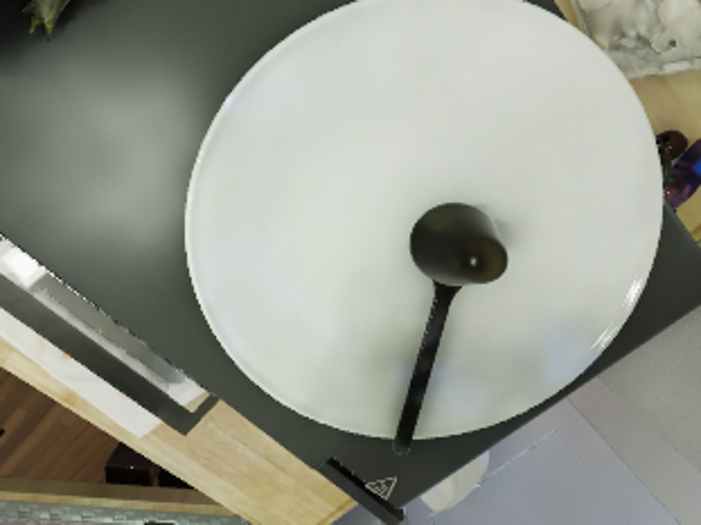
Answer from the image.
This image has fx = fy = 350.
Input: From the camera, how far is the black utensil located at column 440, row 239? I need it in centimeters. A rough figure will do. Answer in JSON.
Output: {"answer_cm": 13}
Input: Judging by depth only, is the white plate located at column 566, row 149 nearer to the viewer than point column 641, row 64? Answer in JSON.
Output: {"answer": true}
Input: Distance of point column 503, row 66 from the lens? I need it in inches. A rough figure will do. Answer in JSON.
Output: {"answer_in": 5}
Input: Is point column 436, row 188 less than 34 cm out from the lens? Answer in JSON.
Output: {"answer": true}
